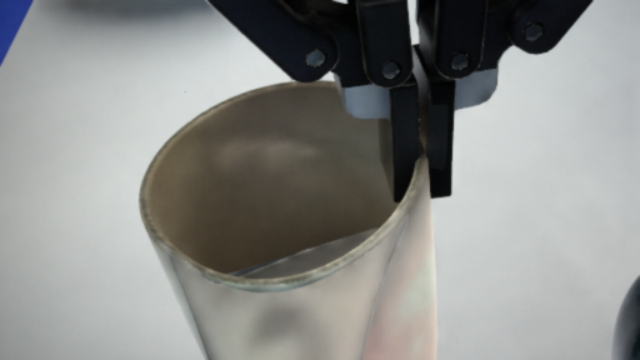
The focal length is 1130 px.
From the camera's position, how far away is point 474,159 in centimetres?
51.0

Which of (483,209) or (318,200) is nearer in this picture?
(318,200)

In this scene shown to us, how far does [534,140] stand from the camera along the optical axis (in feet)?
1.689

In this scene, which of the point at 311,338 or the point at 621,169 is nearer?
the point at 311,338

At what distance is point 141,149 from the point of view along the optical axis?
1.821ft

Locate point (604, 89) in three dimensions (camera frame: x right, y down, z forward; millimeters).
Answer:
(136, -43, 539)

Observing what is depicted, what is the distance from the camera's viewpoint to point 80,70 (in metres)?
0.626

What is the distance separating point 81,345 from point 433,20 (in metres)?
0.231

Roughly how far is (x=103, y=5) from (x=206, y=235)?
379mm

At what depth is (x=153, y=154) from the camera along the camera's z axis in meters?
0.550

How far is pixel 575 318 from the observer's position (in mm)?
423

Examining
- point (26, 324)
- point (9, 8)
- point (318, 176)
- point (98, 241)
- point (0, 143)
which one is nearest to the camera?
point (318, 176)

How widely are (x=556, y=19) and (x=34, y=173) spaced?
0.342 meters

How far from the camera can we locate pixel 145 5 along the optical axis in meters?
0.678

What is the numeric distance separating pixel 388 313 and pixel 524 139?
0.243m

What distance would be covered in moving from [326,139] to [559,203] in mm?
168

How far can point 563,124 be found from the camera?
0.522m

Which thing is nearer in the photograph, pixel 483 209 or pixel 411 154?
pixel 411 154

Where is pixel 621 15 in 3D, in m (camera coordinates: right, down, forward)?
(0.158, -0.086, 0.591)

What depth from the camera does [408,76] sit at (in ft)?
0.914

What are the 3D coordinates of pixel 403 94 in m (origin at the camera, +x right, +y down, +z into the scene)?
(0.021, -0.022, 0.284)

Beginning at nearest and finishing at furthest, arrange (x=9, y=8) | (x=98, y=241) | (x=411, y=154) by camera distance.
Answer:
(x=411, y=154)
(x=98, y=241)
(x=9, y=8)
